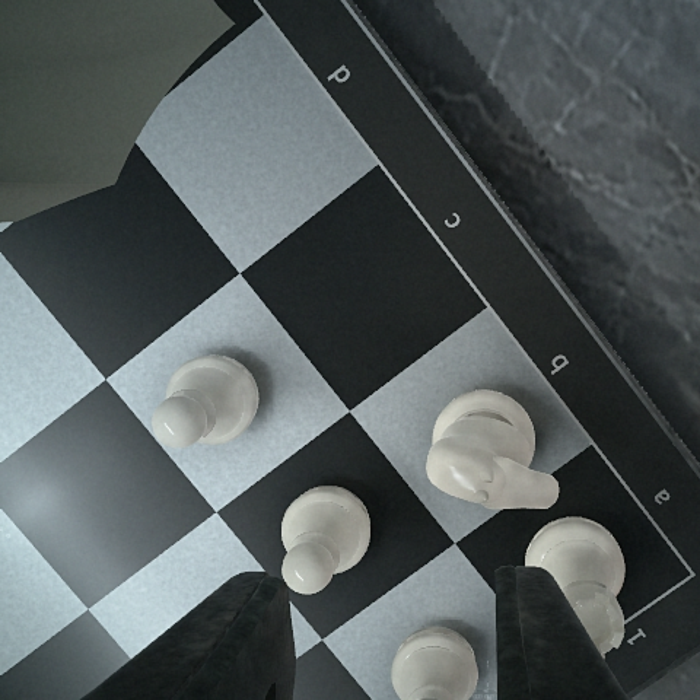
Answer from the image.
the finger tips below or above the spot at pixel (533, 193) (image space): below
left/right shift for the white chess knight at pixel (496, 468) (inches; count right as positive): 0.5
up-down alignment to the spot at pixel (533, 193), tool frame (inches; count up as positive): 1.0
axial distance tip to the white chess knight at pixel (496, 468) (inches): 1.3
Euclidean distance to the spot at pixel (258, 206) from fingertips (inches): 3.3
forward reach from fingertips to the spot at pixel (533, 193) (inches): 3.6
